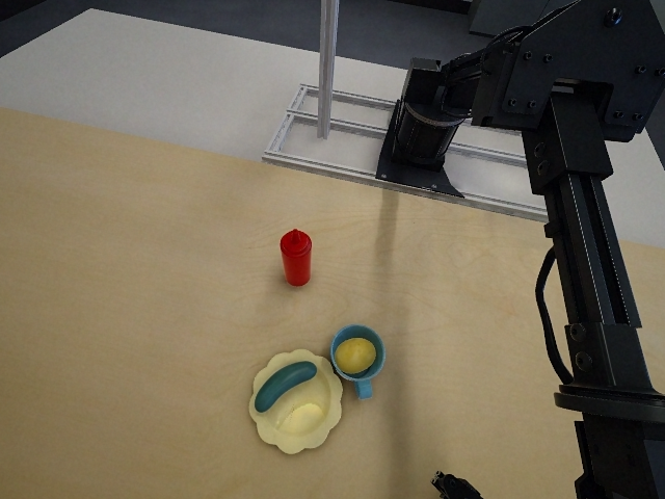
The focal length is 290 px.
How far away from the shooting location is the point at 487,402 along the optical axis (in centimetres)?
32.1

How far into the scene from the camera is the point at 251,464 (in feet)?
0.908

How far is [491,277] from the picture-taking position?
1.339ft

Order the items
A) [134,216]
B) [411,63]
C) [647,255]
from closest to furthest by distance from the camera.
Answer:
1. [411,63]
2. [134,216]
3. [647,255]

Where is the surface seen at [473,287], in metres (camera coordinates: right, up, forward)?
(0.194, -0.052, 0.397)

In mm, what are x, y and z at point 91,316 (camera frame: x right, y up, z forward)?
(-283, -79, 339)

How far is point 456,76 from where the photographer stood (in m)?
0.345

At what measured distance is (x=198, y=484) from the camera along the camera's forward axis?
0.872 ft

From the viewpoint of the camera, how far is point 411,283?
0.394m

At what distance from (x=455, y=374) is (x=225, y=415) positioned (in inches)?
10.10

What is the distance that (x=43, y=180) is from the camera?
0.442m

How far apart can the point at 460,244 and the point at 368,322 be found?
0.193 meters

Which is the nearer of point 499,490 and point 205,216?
point 499,490

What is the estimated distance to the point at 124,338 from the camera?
12.95 inches

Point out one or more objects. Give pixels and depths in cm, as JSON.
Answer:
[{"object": "red squeeze bottle", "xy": [301, 253], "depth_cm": 30.5}, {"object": "teal cucumber", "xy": [280, 382], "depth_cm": 29.0}, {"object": "yellow potato", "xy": [360, 355], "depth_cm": 30.0}]

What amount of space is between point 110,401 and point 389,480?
290 mm

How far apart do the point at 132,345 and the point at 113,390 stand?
4.6cm

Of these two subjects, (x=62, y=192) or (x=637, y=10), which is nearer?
(x=637, y=10)
